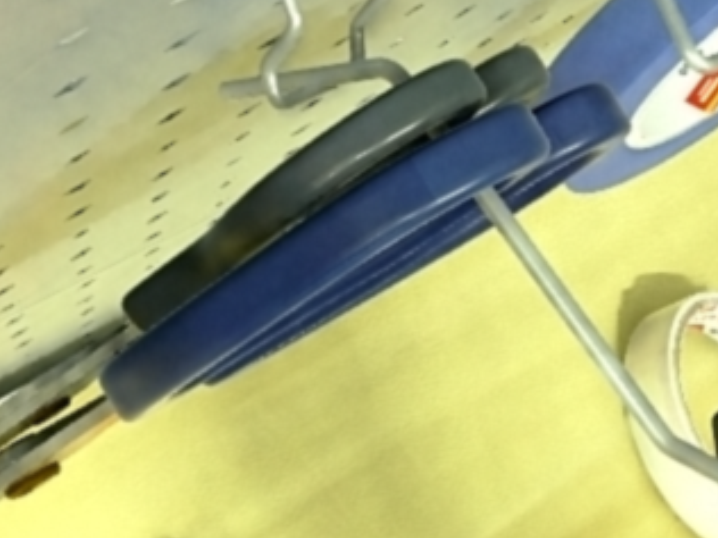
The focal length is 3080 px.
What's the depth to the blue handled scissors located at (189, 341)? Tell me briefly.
Looks like 43.7 centimeters.
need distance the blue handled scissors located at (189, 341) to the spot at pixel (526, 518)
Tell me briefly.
Around 43.4 centimeters.
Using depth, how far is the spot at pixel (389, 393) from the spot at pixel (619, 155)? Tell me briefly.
About 18.0 centimeters apart.
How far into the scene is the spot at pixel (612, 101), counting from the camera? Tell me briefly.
47.1 centimeters from the camera.
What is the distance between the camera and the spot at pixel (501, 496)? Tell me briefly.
85.8 centimeters, roughly.
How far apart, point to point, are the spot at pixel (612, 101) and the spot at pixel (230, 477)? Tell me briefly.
Looks like 33.3 centimeters.
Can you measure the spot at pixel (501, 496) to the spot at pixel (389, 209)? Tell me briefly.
roughly 44.5 centimeters
